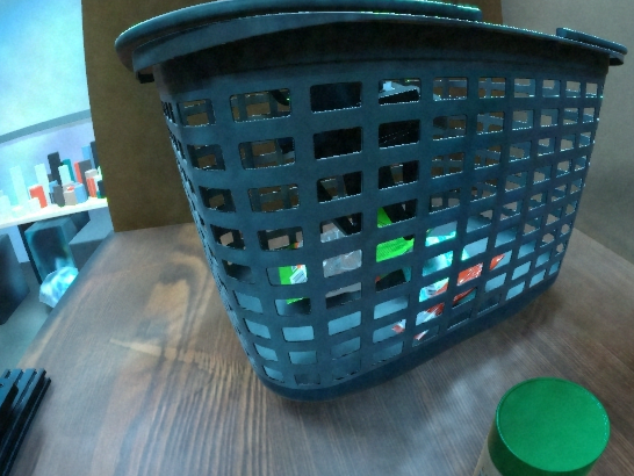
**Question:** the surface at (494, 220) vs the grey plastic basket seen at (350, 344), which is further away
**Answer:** The grey plastic basket seen at (350, 344) is the farther one.

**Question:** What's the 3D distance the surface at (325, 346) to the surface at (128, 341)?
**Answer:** About 0.267 m.

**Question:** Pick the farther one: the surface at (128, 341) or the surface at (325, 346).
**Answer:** The surface at (128, 341) is the more distant one.

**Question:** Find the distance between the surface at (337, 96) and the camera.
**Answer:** Maybe 0.250 m.

